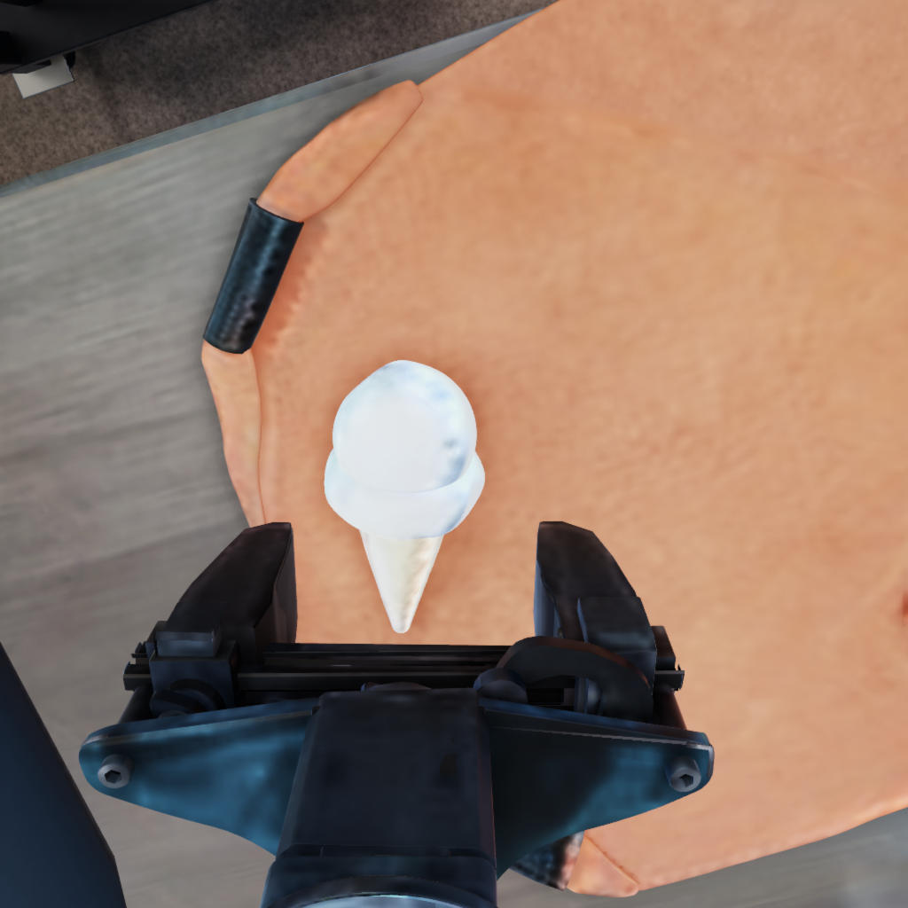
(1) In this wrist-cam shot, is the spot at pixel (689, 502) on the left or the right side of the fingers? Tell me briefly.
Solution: Going by the photo, right.
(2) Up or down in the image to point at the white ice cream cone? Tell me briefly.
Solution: Move up in the image.
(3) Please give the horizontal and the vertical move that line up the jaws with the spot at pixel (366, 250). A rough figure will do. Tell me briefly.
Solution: That's 1 cm left and 6 cm up.
